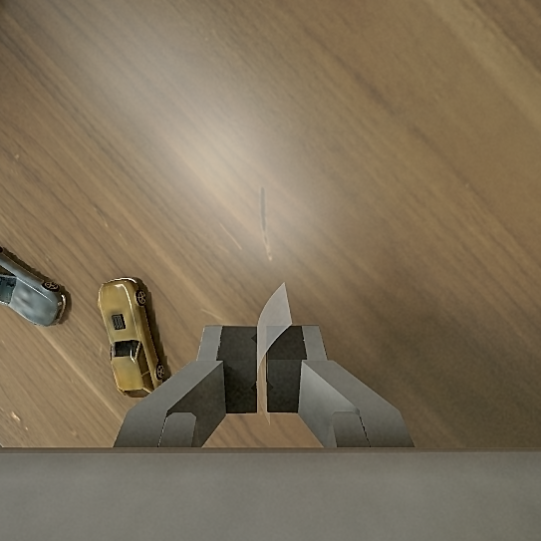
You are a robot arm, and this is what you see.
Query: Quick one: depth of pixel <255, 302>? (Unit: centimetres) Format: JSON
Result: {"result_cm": 21}
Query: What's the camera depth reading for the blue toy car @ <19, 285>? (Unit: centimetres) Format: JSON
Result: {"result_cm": 22}
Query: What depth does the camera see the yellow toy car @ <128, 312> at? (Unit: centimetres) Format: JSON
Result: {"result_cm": 21}
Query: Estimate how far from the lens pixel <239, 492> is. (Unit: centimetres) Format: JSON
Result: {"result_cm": 5}
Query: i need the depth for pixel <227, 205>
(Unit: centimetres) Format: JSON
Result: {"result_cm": 20}
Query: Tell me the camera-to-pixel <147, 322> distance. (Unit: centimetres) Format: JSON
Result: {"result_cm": 22}
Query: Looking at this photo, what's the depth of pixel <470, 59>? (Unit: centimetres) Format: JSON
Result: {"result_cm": 16}
